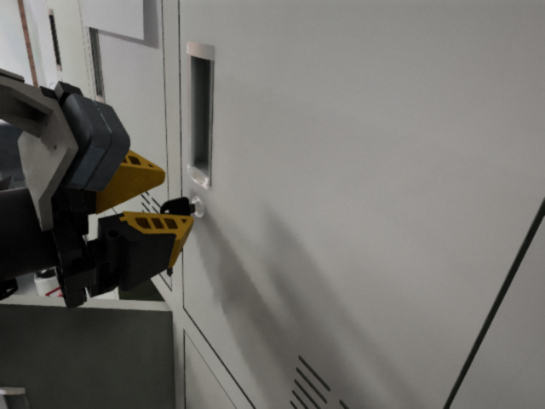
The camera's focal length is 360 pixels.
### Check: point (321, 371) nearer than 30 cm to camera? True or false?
true

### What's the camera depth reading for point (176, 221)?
~27 cm

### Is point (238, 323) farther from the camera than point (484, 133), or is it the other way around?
point (238, 323)

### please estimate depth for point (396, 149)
~15 cm

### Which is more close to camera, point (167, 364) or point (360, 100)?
point (360, 100)

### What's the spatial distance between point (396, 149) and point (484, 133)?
~3 cm

